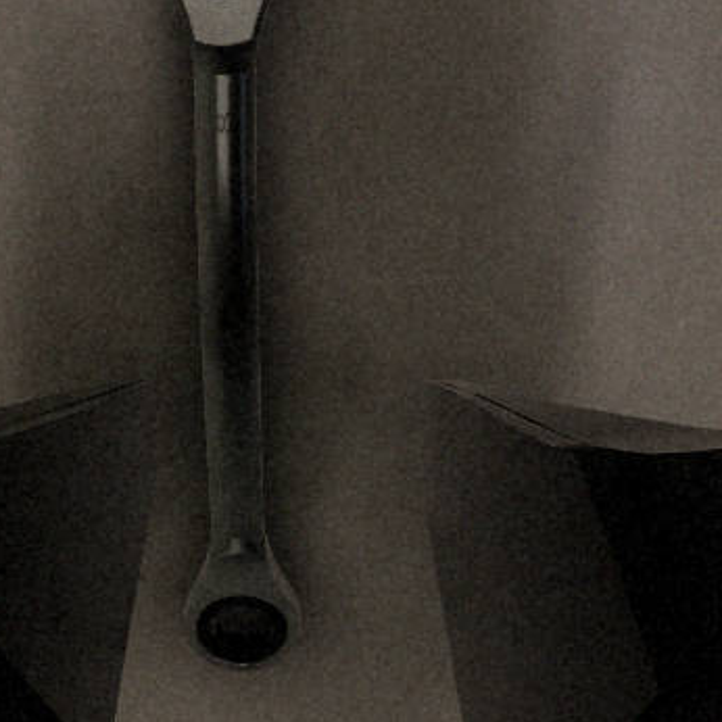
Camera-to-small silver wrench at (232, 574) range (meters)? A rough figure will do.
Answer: 0.14 meters
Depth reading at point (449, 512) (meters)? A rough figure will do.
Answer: 0.10 meters
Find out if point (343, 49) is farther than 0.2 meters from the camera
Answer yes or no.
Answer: No
